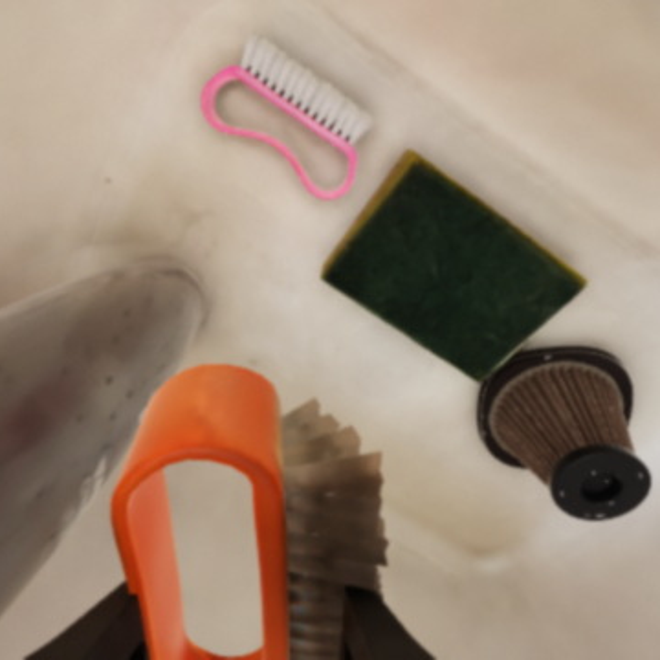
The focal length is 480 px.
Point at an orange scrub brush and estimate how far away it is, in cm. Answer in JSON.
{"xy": [305, 514], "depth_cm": 8.6}
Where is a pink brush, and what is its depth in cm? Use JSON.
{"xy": [286, 94], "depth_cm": 23.1}
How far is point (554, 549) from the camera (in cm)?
34.5
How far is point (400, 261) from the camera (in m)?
0.26
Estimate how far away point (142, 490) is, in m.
0.09
